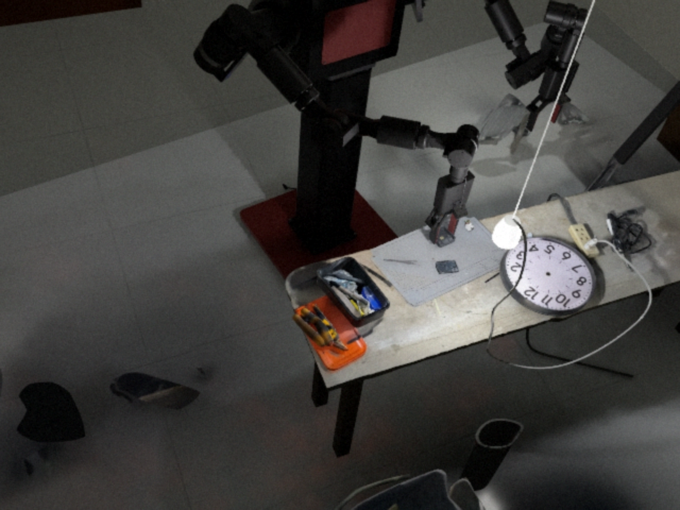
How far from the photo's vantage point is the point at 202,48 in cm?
178.8

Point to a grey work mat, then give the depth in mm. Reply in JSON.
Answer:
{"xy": [475, 262], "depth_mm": 2041}

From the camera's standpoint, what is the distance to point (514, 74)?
2249 millimetres

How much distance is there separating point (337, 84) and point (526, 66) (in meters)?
0.59

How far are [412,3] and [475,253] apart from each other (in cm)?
75.6

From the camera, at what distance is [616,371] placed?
249.2 centimetres

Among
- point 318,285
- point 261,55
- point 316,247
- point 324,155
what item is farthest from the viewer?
point 316,247

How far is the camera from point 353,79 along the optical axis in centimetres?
217.6

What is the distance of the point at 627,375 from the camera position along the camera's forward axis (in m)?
2.48

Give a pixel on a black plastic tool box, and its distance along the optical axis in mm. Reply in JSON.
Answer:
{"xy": [339, 264], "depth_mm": 1947}

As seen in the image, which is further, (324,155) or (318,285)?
(324,155)

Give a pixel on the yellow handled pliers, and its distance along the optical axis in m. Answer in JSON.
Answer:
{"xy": [325, 332], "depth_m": 1.812}

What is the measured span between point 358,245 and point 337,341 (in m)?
0.95

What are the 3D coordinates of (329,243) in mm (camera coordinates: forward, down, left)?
(2708, -41, 37)

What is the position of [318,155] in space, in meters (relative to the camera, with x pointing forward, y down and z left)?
(2.375, -0.321, 0.070)

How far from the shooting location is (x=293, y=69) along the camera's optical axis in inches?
68.73

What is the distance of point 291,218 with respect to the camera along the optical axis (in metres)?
2.78

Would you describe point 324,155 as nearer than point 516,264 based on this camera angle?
No

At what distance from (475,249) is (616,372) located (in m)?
0.81

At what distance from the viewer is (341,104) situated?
2225mm
